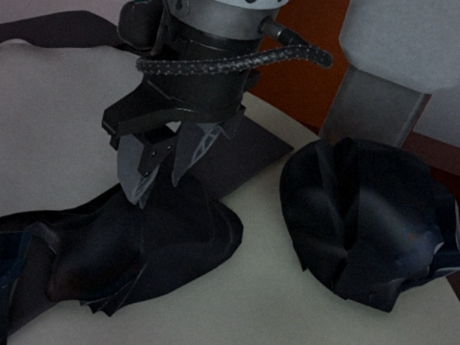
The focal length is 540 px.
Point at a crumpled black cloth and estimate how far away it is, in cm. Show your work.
Pixel: (178, 253)
Opposite edges: (118, 193), (158, 296)
Size in the image = √((158 - 118)² + (296 - 193)²) = 110 px
Actual size ≈ 9.3 cm
Depth = focal length · actual size / size in the image = 540 · 9.3 / 110 = 45.7 cm
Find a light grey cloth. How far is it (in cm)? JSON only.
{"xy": [43, 147], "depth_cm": 53.8}
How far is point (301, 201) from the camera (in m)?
0.476
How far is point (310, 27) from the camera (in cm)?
192.1
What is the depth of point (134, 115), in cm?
34.5
